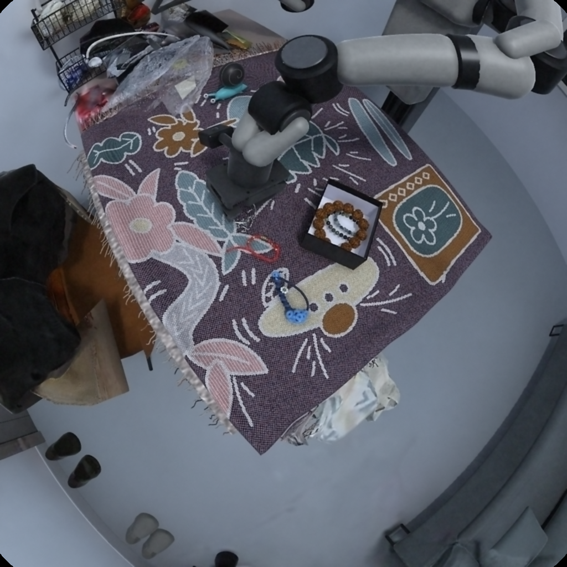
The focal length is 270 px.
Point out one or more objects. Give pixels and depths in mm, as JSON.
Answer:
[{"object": "clear plastic bag", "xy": [182, 73], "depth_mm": 449}, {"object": "turquoise figurine", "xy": [234, 82], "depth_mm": 470}, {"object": "brown bead bracelet", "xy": [326, 208], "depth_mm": 447}, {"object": "blue twisted cord", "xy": [294, 316], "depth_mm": 407}]

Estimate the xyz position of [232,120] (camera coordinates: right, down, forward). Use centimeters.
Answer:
(-11.0, -35.2, 50.6)

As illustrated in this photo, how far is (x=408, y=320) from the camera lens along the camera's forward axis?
1.422 ft

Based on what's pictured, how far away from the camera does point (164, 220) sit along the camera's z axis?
1.465 feet

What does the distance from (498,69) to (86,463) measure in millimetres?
1768

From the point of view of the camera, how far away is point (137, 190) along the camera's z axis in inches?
17.73

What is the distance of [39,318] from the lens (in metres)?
0.32

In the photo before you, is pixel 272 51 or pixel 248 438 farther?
pixel 272 51

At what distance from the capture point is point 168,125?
489 mm

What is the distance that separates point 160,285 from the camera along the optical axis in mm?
400

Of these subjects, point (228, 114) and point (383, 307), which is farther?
point (228, 114)

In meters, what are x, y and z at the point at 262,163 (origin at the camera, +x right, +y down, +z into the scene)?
(-0.024, -0.137, 0.287)

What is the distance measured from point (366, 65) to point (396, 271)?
1.184ft

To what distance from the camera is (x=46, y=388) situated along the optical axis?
12.22 inches

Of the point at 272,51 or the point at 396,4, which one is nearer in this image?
the point at 396,4

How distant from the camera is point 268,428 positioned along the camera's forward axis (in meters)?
0.38

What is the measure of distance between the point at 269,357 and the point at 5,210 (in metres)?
0.58

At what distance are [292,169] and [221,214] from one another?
0.539 feet
